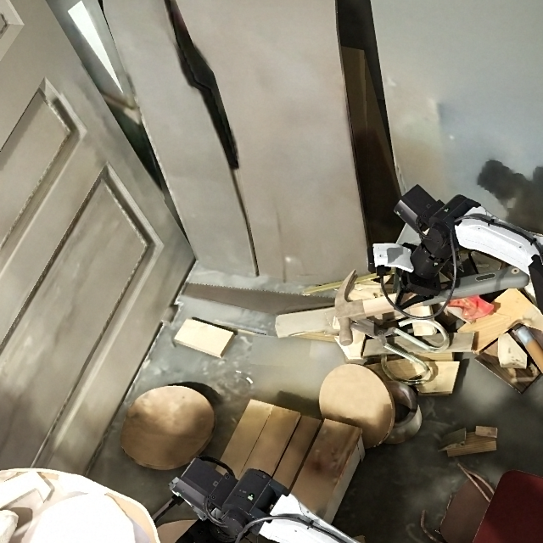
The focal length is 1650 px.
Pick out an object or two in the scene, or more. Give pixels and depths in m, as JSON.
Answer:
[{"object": "hand saw", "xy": [281, 306], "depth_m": 3.254}, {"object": "hammer", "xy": [358, 306], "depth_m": 3.000}, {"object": "wood offcut", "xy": [489, 360], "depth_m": 3.066}, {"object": "large round wooden disc", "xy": [171, 441], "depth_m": 3.049}]

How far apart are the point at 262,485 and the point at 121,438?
784 millimetres

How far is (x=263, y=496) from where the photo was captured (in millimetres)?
2331

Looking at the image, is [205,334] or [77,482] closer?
[77,482]

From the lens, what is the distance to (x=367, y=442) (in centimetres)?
298.3

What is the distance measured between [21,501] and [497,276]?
1.014m

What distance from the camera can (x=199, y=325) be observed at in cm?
323.9

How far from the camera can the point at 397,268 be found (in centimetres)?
296.4

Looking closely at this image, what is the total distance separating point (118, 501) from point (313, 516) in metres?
0.282

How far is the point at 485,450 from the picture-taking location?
296.4cm

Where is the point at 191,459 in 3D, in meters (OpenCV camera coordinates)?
(-0.147, 0.346, 3.029)

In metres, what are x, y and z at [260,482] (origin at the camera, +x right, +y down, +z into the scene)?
(-0.015, 0.299, 2.337)

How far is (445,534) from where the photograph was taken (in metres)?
2.864

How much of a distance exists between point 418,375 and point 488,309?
0.590 ft

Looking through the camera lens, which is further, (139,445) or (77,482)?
(139,445)

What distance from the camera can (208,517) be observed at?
7.767 feet

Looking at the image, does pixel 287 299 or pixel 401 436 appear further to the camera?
pixel 287 299

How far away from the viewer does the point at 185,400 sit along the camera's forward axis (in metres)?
3.096
